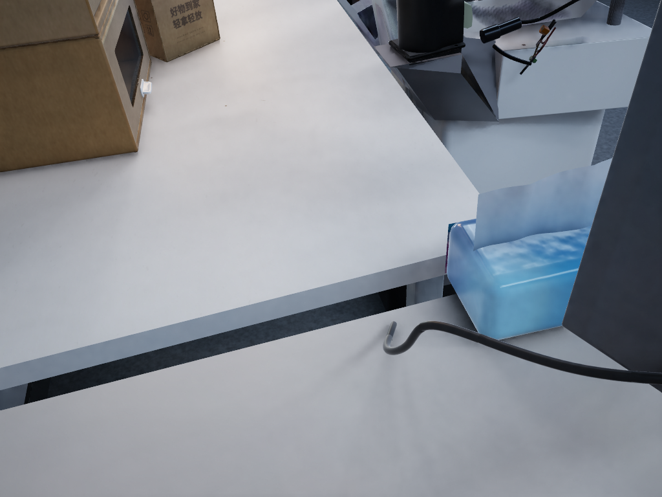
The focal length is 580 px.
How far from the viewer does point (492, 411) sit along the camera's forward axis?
398 millimetres

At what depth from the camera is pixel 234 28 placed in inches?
39.82

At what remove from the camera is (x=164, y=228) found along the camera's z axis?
0.583 m

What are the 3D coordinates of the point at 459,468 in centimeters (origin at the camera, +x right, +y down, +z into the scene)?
(8.2, 14.0, 36.8)

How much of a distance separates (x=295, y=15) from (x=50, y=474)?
87.6 centimetres

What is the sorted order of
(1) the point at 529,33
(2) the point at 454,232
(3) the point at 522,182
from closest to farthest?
1. (2) the point at 454,232
2. (1) the point at 529,33
3. (3) the point at 522,182

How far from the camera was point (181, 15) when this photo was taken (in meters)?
0.904

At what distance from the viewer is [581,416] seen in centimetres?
39.0

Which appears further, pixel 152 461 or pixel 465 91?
pixel 465 91

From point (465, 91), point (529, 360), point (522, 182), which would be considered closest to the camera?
point (529, 360)

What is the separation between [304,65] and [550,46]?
49.3cm

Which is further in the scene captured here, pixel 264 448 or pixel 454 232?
pixel 454 232

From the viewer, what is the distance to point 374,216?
1.885 feet

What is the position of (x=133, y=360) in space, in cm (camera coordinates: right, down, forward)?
(-47.9, 27.2, 140.3)

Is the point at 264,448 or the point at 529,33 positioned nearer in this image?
the point at 264,448

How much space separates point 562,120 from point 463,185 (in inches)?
29.03

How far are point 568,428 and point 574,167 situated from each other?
105.2 cm

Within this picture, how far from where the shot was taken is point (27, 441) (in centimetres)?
40.5

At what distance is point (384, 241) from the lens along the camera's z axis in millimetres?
544

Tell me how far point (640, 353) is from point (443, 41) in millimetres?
685

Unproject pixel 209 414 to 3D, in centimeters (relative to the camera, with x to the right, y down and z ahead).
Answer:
(-8.6, 11.8, 41.2)

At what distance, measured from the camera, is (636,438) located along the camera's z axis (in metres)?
0.376

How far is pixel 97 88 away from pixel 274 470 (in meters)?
0.473
